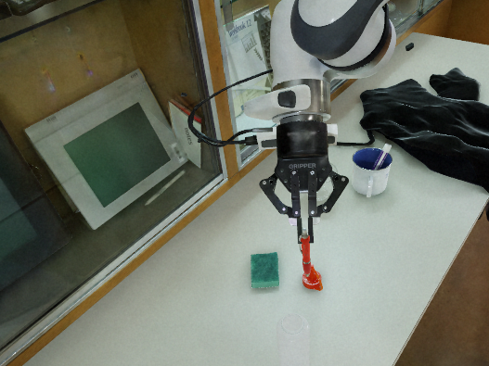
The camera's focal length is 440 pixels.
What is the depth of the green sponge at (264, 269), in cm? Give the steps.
Physical span: about 6.0 cm
Endpoints: (250, 270), (278, 269)
Span in the image = sqrt((278 - 250)^2 + (270 - 269)^2) = 28 px
Depth = focal length * physical span / span in the image = 440 * 6.0 / 28 = 94.3 cm
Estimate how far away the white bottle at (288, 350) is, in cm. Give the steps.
Physical span: about 4.9 cm
Endpoints: (278, 350), (308, 350)
Span in the image = 308 - 278 = 30 px
Depth = focal length * physical span / span in the image = 440 * 4.9 / 30 = 71.9 cm
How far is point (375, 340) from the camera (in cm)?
82.4
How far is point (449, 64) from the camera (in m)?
1.620
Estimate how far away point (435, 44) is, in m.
1.752
